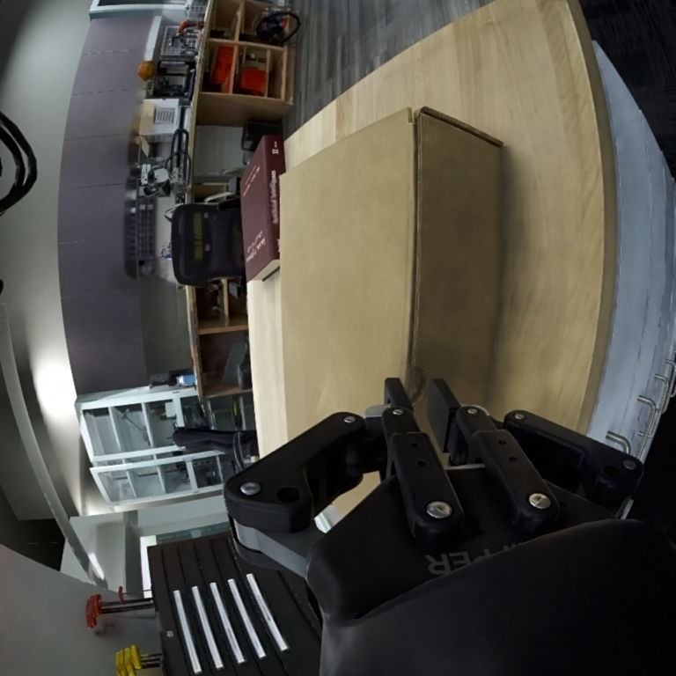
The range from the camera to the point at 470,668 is 2.2 centimeters.
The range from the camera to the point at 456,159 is 17.4 centimeters.
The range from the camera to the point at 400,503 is 7.8 centimeters.
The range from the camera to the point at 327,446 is 10.2 centimeters.
